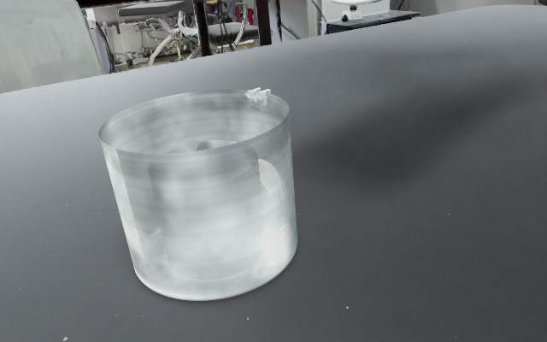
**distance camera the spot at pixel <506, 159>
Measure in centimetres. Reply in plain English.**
Somewhere near 21 centimetres.

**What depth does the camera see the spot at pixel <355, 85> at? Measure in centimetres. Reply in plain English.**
35 centimetres, roughly.

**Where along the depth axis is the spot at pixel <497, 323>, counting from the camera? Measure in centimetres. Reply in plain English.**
I'd say 12 centimetres.

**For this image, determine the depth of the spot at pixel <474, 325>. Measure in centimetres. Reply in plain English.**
It's roughly 12 centimetres from the lens.

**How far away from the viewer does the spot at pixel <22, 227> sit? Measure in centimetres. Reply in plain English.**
Close to 19 centimetres.

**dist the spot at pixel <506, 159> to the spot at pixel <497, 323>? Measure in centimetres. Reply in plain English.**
11 centimetres or so.

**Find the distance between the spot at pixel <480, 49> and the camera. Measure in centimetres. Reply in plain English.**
The spot at pixel <480, 49> sits about 43 centimetres away.

